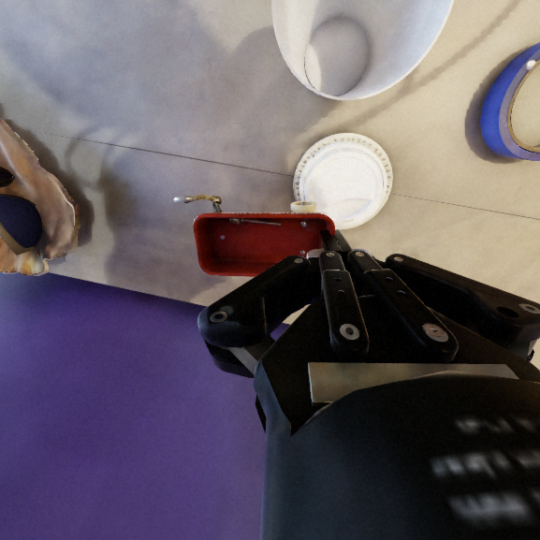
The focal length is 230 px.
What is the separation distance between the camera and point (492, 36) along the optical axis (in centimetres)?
14.9

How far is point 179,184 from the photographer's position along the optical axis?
26.8cm

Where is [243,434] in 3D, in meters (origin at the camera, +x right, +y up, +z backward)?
(-0.026, -0.165, -0.276)

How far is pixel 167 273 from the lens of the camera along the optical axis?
1.149ft

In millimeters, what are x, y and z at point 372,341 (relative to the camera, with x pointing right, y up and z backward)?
(34, -21, -78)

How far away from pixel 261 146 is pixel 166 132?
110 mm

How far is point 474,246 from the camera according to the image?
0.822 feet

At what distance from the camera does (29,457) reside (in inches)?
9.79

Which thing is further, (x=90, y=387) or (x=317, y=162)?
(x=90, y=387)

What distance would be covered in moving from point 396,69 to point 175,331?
0.396 metres

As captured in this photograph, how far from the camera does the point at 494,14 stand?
14.1 centimetres

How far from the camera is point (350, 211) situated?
9.18 inches

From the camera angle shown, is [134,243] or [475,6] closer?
[475,6]

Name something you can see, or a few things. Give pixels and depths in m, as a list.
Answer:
- white round disc (358, 138): 0.200 m
- dark sunglasses (10, 225): 0.273 m
- red toy cart (260, 240): 0.179 m

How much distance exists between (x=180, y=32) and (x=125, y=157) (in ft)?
0.480

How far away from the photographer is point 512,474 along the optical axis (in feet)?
0.095

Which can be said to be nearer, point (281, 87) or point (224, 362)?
point (224, 362)

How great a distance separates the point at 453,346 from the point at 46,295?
1.783 ft
